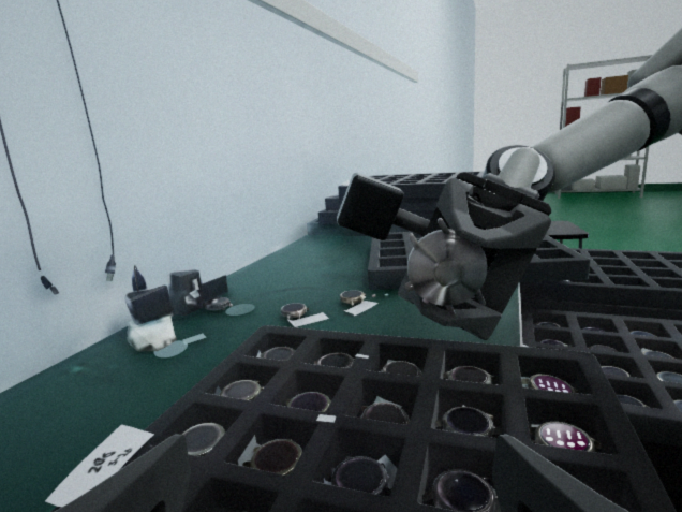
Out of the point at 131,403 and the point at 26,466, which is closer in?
The point at 26,466.
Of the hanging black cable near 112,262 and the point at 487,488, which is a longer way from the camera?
The hanging black cable near 112,262.
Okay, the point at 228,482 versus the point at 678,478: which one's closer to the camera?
The point at 228,482.
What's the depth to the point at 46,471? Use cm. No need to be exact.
35 cm.
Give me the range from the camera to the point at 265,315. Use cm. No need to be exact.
65 cm.
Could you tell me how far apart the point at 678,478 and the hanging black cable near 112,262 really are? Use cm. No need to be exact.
78 cm.
